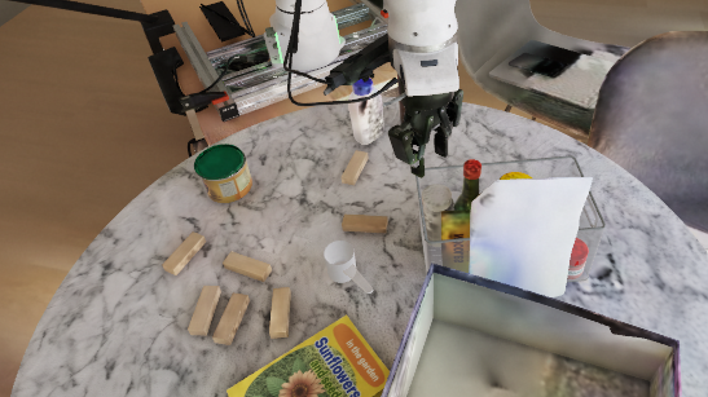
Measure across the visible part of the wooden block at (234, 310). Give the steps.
Actual size ≈ 7.7 cm
Edge pixels: (220, 343), (242, 293)
Apparent size = sqrt((242 - 220)^2 + (343 - 293)^2) = 55 px
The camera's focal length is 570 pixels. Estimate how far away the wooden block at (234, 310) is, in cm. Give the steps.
Distance = focal length * actual size / apparent size = 570 * 7.7 / 55 = 79.8 cm
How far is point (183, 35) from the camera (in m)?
1.463
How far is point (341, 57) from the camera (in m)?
1.344
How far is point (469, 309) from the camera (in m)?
0.790
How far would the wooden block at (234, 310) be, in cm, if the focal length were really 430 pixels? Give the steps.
Distance = focal length * actual size / apparent size = 430 * 7.7 / 55 = 60.2 cm
